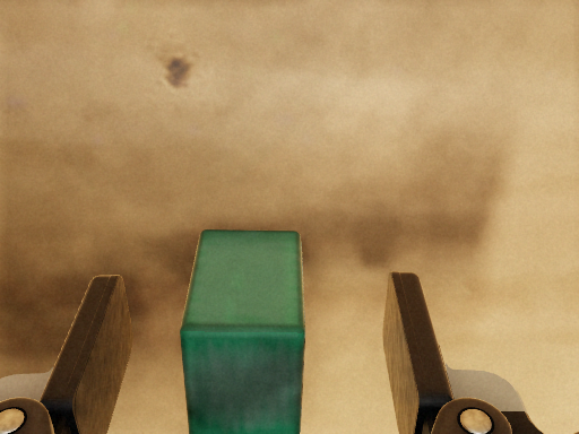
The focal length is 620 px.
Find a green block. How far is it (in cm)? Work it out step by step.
Pixel: (234, 323)
Edges: (180, 331), (305, 331)
Size in the image = 305 − 180 = 125 px
Real size ≈ 2.5 cm
Distance = focal length × real size / size in the image = 620 × 2.5 / 125 = 12.4 cm
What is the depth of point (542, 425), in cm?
19.9
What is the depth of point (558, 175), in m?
0.151
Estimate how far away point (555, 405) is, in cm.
19.4
